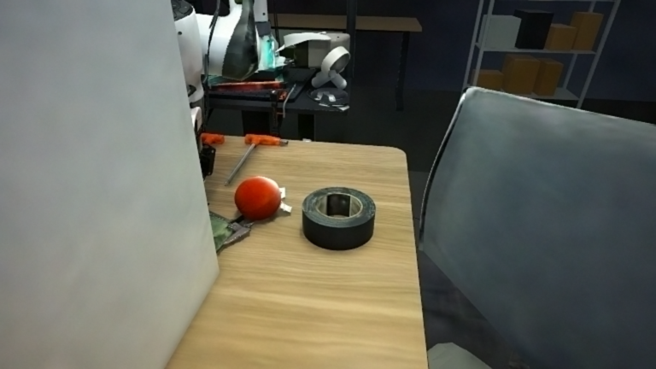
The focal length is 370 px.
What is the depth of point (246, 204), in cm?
64.2
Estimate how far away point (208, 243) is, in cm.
51.1
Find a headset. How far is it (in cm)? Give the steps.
Position in the image: (315, 43)
Edges: (312, 32), (312, 68)
Apparent size = 68 - 32 = 36 px
Actual size ≈ 9.7 cm
Depth = focal length × actual size / apparent size = 370 × 9.7 / 36 = 99.7 cm
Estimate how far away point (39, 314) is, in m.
0.252
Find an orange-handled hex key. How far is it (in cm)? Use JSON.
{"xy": [256, 138], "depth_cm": 95.4}
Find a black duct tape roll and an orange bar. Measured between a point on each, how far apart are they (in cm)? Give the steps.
Black duct tape roll: pixel (326, 201), depth ≈ 66.9 cm
Orange bar: pixel (272, 84), depth ≈ 104.7 cm
Difference across the image ≈ 35.2 cm
Depth difference = 104.7 - 66.9 = 37.8 cm
Total distance = √(difference across the image² + depth difference²) = √(35.2² + 37.8²) = 51.7 cm
